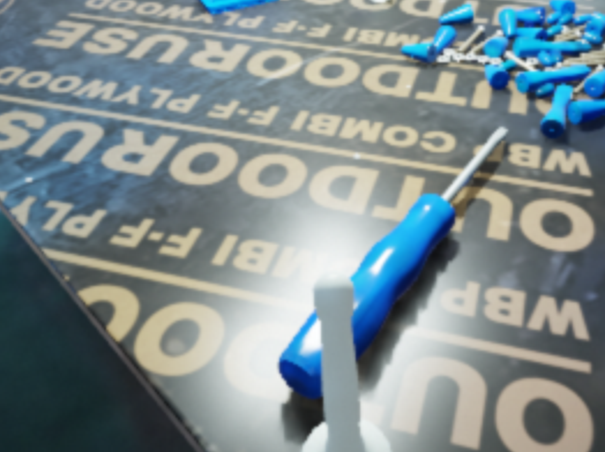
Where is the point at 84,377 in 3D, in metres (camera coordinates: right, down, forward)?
(-0.372, 0.261, 1.169)

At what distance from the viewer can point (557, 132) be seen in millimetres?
262

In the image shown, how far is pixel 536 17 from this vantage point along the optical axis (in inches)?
12.98

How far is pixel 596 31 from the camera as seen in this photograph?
1.043 ft

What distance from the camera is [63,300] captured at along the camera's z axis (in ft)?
4.254

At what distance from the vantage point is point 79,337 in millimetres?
1230

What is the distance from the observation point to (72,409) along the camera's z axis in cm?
112.6

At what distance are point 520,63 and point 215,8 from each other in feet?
0.563

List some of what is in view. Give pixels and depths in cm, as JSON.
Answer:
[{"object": "blue screwdriver", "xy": [370, 314], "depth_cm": 18.9}]

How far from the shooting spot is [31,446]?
1086 mm

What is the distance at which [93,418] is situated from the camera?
111.0cm

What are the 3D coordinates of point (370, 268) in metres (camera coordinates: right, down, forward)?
(0.022, 0.013, 0.200)
